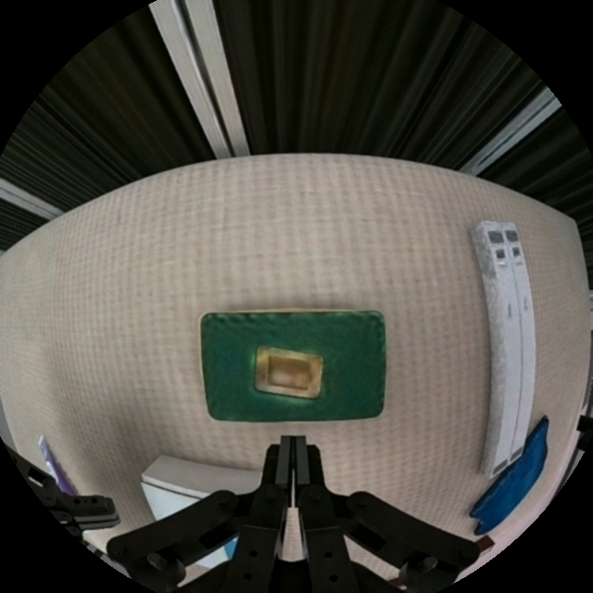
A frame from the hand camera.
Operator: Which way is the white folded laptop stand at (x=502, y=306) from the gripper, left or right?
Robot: Confirmed: right.
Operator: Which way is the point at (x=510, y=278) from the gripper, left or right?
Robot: Confirmed: right.
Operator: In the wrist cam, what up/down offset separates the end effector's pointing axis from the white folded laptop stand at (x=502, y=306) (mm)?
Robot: Looks like 75 millimetres up.
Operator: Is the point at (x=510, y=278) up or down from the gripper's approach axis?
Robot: It's up in the gripper's frame.
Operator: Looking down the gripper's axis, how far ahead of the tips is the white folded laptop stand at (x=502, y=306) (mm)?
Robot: Something like 38 millimetres.
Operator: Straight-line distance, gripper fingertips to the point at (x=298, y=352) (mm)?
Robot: 59 millimetres.
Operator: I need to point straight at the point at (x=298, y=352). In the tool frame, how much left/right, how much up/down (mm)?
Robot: Shift 3 millimetres right and 54 millimetres up.
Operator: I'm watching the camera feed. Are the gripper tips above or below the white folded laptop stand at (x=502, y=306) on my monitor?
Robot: In the frame, the gripper tips are below the white folded laptop stand at (x=502, y=306).
